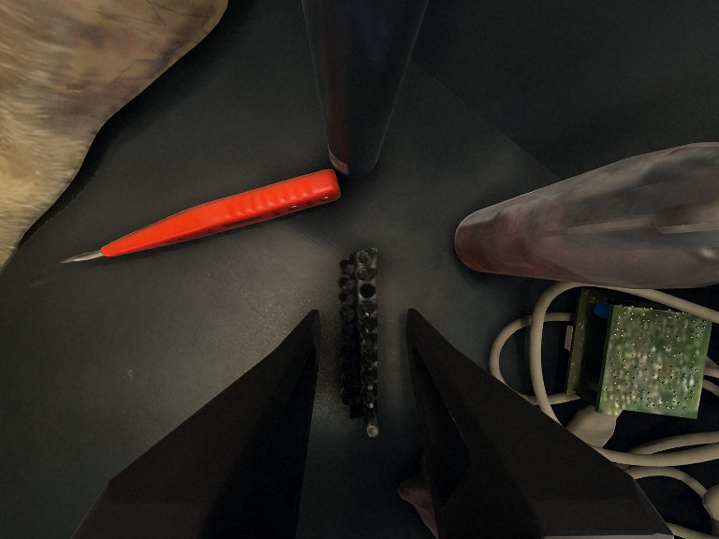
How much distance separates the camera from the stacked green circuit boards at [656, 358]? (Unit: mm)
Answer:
108 mm
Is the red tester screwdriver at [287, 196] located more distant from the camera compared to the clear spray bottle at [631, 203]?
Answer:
yes
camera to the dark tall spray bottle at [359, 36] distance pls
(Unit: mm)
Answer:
46 mm
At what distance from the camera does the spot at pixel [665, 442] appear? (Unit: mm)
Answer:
132 mm
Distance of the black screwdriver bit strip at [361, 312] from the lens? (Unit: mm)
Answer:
114 mm
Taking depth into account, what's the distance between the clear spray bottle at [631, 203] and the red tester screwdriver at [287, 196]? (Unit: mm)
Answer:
108 mm
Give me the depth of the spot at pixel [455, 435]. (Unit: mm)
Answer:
84 mm
